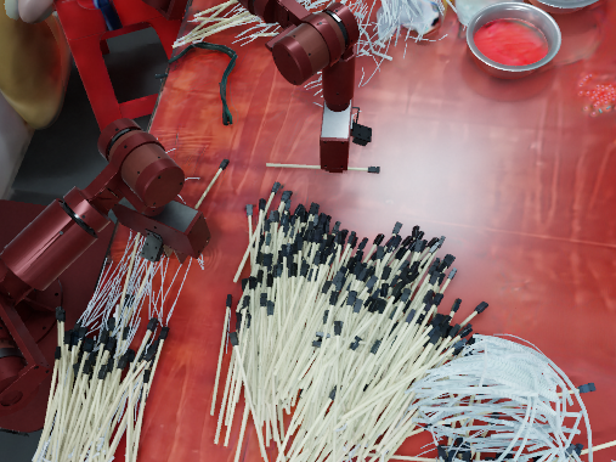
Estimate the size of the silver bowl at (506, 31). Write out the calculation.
Actual size ≈ 16.7 cm
Edges: (472, 55), (553, 20)
Size in pixels = √((553 - 472)² + (55 - 20)²) = 88 px
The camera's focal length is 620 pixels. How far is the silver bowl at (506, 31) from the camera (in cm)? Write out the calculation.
Distance = focal length × actual size / size in pixels = 620 × 16.7 / 88 = 117.7 cm
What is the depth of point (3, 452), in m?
1.597
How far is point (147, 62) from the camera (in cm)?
208.2
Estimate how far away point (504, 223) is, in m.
1.022
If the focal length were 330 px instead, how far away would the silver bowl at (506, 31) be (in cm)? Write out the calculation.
Distance = focal length × actual size / size in pixels = 330 × 16.7 / 88 = 62.6 cm
